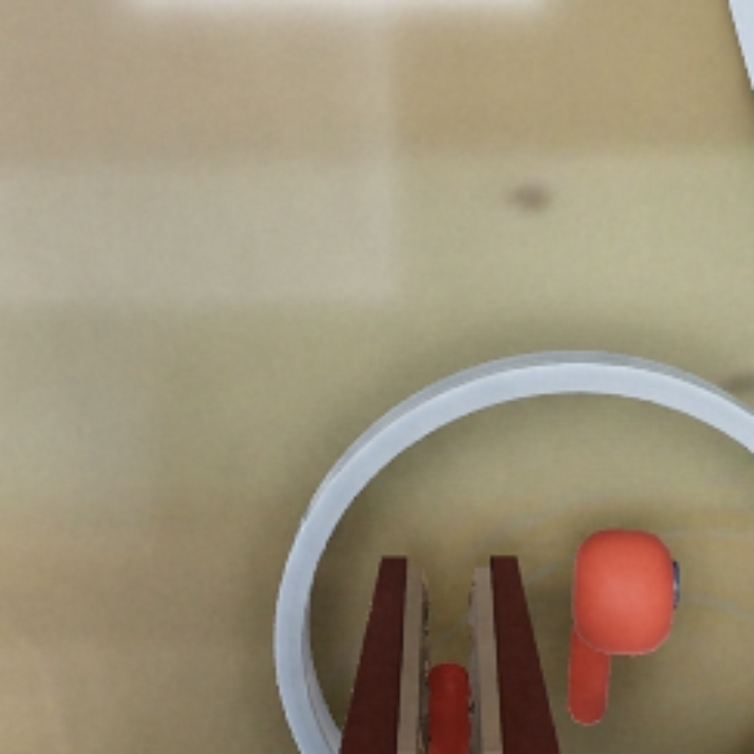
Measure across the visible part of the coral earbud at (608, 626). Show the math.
Physical span ≈ 1.3 cm
Edge pixels: (574, 625), (669, 630)
Span in the image = √((669 - 574)² + (630 - 625)²) = 95 px
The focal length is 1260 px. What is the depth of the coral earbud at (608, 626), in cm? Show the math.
Distance from the camera = focal length × physical span / span in the image = 1260 × 1.3 / 95 = 17.2 cm
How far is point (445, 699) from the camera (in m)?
0.160
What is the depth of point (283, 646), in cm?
18.3
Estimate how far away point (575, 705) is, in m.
0.189
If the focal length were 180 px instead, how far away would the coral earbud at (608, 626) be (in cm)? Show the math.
Distance from the camera = focal length × physical span / span in the image = 180 × 1.3 / 95 = 2.5 cm
